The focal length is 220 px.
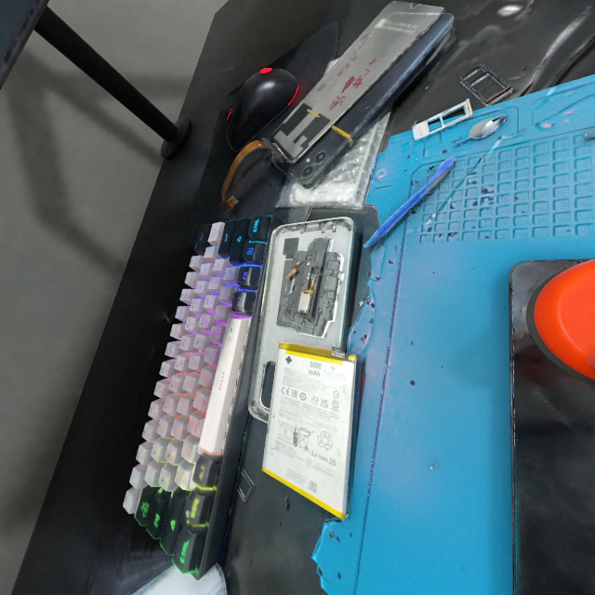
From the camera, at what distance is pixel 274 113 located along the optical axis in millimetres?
277

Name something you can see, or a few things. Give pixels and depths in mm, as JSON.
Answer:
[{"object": "white phone battery", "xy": [309, 396], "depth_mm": 156}, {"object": "dark blue phone", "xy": [308, 166], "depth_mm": 205}, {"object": "black computer mouse", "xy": [276, 86], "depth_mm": 261}, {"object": "bubble wrap bag", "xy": [359, 156], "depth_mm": 192}, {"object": "grey phone screen", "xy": [309, 130], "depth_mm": 216}, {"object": "silver phone back cover", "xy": [270, 343], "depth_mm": 194}]

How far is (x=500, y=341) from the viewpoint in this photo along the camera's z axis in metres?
0.121

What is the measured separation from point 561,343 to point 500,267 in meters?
0.054

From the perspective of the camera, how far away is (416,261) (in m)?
0.154

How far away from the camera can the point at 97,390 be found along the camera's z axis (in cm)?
35.2

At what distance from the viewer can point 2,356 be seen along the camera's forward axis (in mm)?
327

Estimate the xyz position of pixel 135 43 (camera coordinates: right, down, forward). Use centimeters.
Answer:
(-36.1, -56.6, 48.3)

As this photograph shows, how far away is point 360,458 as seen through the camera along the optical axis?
5.52 inches

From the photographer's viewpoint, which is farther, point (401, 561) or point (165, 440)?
point (165, 440)

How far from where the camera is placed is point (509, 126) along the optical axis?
145 mm

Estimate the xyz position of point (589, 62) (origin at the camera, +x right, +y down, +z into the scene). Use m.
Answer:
(0.180, -0.144, 0.133)

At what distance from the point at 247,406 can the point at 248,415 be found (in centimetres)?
1.0

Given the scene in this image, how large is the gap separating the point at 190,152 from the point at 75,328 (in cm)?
38.4

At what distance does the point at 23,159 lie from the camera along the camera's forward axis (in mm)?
347

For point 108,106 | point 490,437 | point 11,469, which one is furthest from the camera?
point 108,106

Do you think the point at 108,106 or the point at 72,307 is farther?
the point at 108,106

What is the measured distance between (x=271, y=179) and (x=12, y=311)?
447 millimetres
